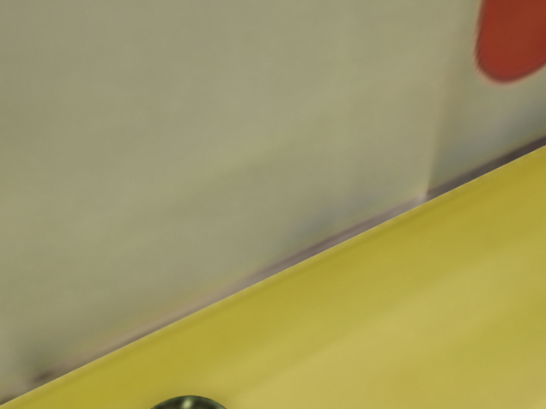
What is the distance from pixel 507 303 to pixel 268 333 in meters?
0.10

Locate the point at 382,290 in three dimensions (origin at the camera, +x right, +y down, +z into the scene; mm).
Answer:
(46, 36, 248)

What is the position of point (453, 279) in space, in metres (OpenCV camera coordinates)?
(0.076, 0.032, 0.251)

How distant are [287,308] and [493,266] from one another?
91 mm

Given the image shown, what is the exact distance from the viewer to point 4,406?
0.22 metres

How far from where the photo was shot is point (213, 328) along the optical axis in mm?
238

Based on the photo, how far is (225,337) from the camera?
0.23 meters

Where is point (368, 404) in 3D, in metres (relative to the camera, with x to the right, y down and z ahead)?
(0.034, 0.071, 0.211)

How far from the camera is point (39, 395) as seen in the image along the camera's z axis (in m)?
0.22

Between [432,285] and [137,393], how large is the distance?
125 mm

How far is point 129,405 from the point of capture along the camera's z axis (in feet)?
0.70

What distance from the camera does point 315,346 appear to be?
229 millimetres

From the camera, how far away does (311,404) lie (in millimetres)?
212

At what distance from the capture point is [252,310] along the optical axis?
24.4cm

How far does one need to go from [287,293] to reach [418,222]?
73 mm

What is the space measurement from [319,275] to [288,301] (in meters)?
0.02

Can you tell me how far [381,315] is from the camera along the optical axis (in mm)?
239
